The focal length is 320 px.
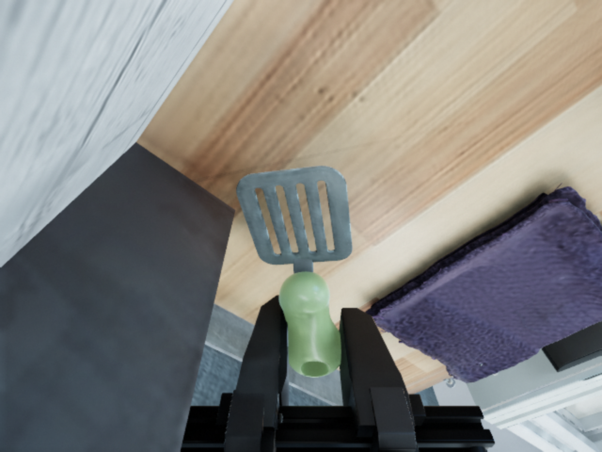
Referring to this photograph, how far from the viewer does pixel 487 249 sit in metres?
0.14

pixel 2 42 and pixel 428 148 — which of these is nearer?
pixel 2 42

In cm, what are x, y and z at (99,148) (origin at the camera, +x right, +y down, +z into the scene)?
(-4.5, -1.7, 7.0)

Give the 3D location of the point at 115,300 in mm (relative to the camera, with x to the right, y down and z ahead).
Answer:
(-45, 18, 77)

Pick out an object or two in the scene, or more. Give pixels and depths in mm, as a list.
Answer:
- purple cloth (469, 330): 174 mm
- spatula (314, 323): 110 mm

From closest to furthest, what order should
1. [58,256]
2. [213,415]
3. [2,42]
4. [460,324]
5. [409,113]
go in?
1. [2,42]
2. [58,256]
3. [213,415]
4. [409,113]
5. [460,324]

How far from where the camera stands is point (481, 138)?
4.84 inches

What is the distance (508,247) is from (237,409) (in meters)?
0.13

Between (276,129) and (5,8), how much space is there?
10.3cm

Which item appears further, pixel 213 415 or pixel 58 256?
pixel 213 415

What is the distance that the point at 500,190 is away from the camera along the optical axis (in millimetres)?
137

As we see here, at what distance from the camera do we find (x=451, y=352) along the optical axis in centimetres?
18.7

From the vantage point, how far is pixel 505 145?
0.12m

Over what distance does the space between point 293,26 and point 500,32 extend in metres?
0.07

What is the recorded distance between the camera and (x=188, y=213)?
0.381ft

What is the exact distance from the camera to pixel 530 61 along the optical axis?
10.7 centimetres

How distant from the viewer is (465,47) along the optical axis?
4.11 inches

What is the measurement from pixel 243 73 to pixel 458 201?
0.338ft
